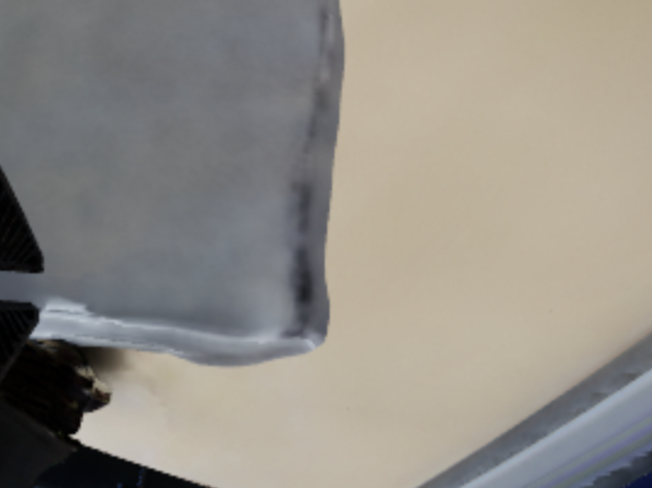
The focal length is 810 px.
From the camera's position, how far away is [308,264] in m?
0.21

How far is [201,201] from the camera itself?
21.3 centimetres

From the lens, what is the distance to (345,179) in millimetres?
494

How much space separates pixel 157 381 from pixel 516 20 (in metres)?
0.46

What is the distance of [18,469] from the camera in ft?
2.04

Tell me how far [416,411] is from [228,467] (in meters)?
0.23

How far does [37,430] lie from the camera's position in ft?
1.86

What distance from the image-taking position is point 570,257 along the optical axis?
53.0 centimetres

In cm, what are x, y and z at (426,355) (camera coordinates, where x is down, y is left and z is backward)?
(8.7, -7.9, -63.0)

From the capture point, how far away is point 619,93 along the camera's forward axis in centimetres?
42.6

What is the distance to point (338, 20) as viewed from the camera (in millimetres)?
256

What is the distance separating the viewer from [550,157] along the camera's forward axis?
46.6cm

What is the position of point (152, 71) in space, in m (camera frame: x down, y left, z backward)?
(-0.052, 0.052, -0.237)

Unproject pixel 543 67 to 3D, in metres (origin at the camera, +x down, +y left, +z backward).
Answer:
(-0.094, -0.117, -0.418)
